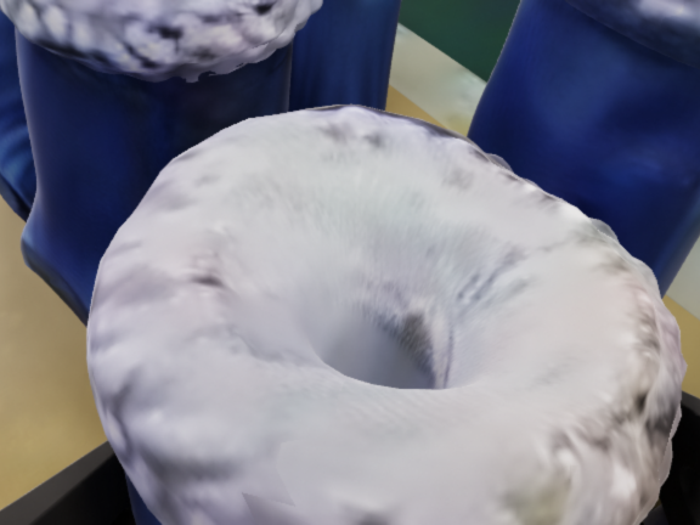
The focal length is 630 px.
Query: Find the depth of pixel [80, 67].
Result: 5.8 inches
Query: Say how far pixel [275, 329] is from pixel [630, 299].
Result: 2.0 inches
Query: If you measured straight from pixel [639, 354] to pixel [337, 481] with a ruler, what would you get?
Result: 1.7 inches
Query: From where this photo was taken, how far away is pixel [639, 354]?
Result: 3.1 inches
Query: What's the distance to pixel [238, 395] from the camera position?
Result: 2.7 inches
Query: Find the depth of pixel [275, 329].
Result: 3.4 inches
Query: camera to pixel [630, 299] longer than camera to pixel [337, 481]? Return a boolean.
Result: true
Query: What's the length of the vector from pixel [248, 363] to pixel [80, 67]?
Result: 4.1 inches
